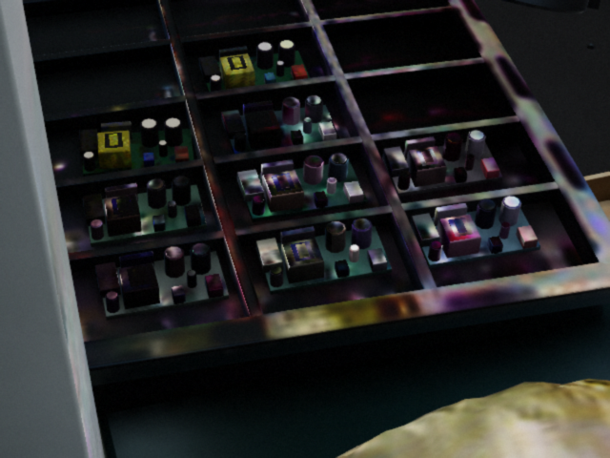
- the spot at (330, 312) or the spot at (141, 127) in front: the spot at (330, 312)
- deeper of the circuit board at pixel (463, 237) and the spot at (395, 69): the spot at (395, 69)
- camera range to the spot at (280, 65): 956 millimetres
